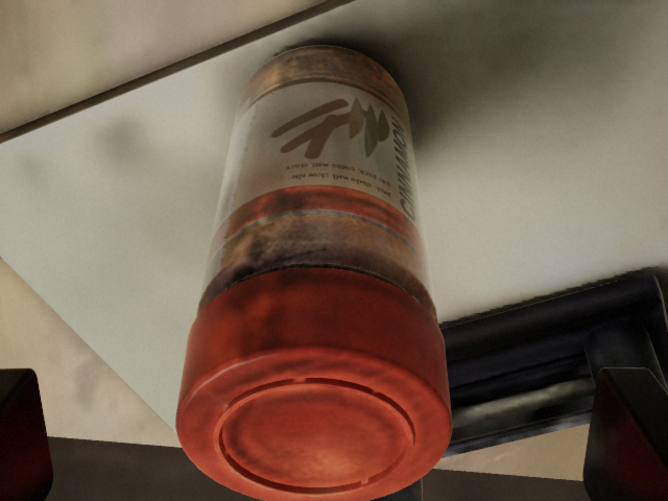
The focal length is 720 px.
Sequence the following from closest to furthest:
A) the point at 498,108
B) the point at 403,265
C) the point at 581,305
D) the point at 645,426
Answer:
the point at 645,426 < the point at 403,265 < the point at 498,108 < the point at 581,305

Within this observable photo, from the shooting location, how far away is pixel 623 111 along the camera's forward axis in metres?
0.225

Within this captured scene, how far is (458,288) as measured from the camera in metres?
0.277

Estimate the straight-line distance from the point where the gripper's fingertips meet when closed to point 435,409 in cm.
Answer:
2.6

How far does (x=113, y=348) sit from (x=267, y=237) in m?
0.179

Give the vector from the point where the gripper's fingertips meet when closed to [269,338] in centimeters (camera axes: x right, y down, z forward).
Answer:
(-0.8, -0.7, 0.4)

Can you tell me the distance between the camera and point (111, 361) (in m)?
0.307

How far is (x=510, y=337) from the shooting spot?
0.273 m

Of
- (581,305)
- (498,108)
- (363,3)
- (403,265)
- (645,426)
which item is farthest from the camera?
(581,305)

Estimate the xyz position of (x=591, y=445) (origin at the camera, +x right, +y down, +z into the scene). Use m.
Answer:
(0.039, 0.029, 0.109)

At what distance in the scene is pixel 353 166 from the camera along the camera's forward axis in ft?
0.538

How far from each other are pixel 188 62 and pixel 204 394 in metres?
0.122

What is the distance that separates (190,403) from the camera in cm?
13.2

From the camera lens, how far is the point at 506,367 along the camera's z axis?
11.09 inches

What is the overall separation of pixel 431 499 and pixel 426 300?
489 mm

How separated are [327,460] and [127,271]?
0.498ft

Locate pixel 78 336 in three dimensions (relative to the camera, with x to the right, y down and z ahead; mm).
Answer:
(-109, 37, 308)

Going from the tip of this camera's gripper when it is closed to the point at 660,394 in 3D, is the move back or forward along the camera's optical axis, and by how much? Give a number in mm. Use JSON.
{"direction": "back", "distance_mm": 23}

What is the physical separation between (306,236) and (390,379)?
1.35 inches

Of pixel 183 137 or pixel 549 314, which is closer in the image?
pixel 183 137

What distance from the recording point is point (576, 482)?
24.74 inches

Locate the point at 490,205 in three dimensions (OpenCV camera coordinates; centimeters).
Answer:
(5.4, -1.6, 25.0)

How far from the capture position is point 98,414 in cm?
34.6

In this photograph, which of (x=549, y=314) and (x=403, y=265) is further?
(x=549, y=314)

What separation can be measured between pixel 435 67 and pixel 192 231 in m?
0.104

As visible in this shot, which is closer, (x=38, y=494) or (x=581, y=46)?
(x=38, y=494)

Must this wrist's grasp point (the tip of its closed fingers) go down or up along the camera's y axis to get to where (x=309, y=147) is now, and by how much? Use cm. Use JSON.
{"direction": "up", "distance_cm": 4.6}
